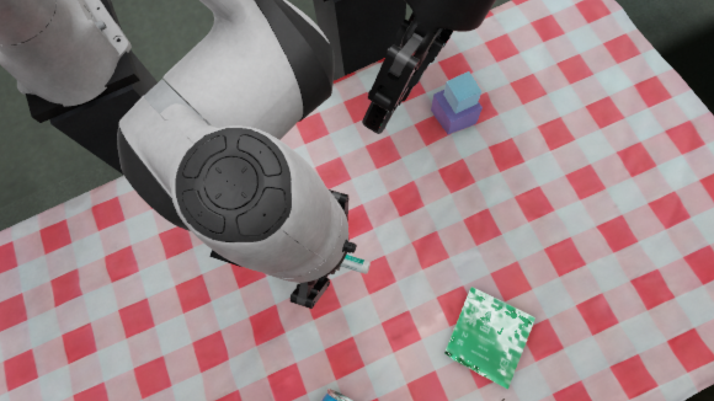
distance from camera to the green flat packet at (506, 327):
65.1 cm
lens-to-spot at pixel (630, 282) distance:
67.0 cm
the light blue cube at (467, 94) range from camera:
66.7 cm
the spot at pixel (314, 245) observed depth:
35.1 cm
